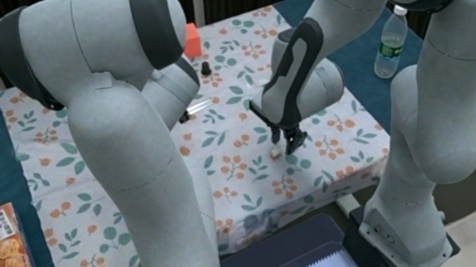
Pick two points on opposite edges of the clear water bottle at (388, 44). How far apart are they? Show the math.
Real span ≈ 6.3 cm
Opposite edges: (379, 42), (402, 48)
Span in pixels = sqrt((402 - 379)^2 + (48 - 42)^2) = 24 px
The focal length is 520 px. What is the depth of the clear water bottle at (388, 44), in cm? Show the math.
Distance from the camera = focal length * real span / span in pixels = 520 * 6.3 / 24 = 136.5 cm
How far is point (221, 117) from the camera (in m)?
1.427
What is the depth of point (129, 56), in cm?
57.6
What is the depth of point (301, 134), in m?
1.224
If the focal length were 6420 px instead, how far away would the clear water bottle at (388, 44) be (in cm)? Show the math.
Distance from the camera = focal length * real span / span in pixels = 6420 * 6.3 / 24 = 1685.2 cm
